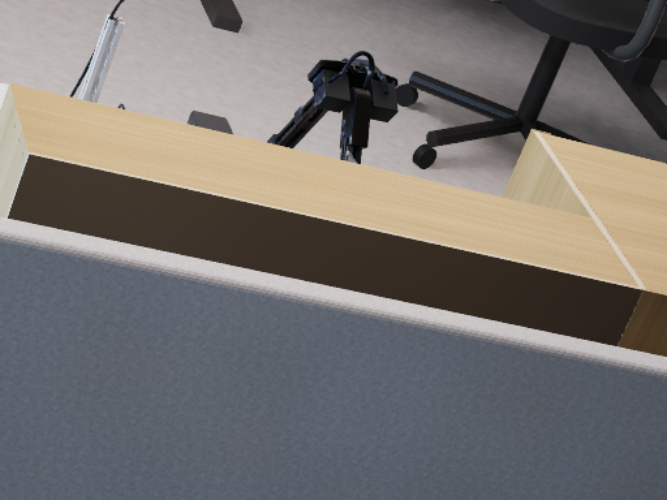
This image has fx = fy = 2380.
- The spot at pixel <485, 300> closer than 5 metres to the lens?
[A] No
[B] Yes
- B
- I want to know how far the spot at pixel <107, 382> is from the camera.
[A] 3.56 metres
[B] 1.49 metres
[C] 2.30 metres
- C
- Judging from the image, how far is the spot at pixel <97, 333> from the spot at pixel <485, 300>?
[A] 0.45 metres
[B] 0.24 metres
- A
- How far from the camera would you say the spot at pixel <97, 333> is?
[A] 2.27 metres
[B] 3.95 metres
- A
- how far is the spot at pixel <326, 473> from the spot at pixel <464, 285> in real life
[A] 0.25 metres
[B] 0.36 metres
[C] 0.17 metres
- A
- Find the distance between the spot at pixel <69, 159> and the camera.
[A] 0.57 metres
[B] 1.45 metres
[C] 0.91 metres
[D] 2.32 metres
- D
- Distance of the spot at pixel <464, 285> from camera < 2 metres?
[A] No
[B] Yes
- A
